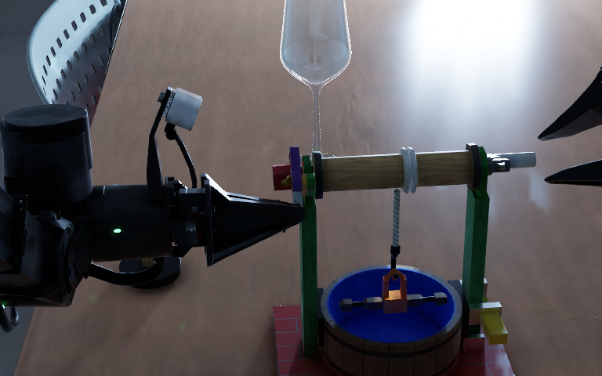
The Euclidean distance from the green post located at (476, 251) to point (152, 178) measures 0.28 m.
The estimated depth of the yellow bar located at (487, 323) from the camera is 0.92 m.
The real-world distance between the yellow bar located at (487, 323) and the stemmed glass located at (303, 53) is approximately 0.38 m.
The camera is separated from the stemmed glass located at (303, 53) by 1.16 m.
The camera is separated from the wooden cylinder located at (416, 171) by 0.87 m.
